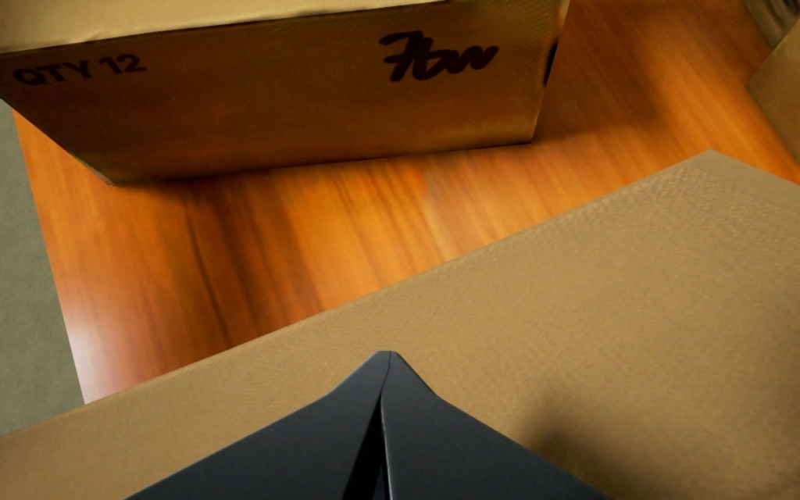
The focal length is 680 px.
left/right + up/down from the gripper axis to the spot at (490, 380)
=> Right 0.027 meters, then down 0.037 meters.
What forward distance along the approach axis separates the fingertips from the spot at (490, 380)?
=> 0.056 meters.
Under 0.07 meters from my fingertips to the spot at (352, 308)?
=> No.
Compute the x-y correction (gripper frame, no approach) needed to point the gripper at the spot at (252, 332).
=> Left 0.090 meters, then down 0.143 meters.
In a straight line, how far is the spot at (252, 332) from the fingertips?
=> 0.317 meters.
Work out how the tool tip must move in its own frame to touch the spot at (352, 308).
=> Left 0.015 meters, then down 0.045 meters, then forward 0.115 meters.
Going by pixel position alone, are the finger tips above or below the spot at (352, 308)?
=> Below.
